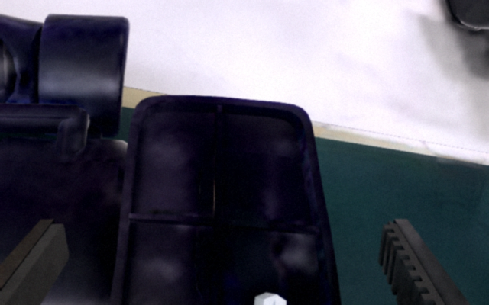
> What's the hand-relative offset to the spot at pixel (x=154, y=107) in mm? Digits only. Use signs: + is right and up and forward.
[-22, +31, +24]
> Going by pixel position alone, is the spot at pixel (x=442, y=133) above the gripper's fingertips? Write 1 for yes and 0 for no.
1
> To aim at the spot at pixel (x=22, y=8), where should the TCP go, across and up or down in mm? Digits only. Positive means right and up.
[-134, +47]
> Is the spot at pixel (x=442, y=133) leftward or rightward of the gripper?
right
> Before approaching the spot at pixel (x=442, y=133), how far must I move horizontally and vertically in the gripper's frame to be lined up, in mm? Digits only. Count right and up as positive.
[+196, -75]
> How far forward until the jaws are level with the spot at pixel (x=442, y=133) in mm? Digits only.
301
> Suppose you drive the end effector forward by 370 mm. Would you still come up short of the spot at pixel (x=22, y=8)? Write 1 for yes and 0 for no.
0
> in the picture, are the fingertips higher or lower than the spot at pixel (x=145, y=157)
lower
